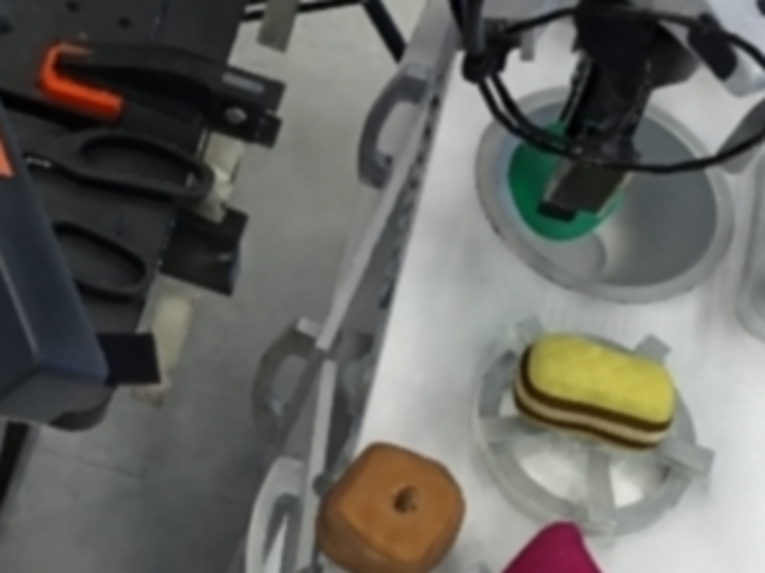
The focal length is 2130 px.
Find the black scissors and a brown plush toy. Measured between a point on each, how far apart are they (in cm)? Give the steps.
Black scissors: pixel (65, 157), depth ≈ 93.9 cm
Brown plush toy: pixel (372, 530), depth ≈ 112.1 cm
Gap in the image plane ≈ 22.6 cm
Depth gap = 112.1 - 93.9 = 18.2 cm
Total distance = √(gap in the image plane² + depth gap²) = √(22.6² + 18.2²) = 29.0 cm
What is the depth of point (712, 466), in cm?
123.9
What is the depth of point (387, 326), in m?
1.25
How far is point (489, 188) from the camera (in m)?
1.30
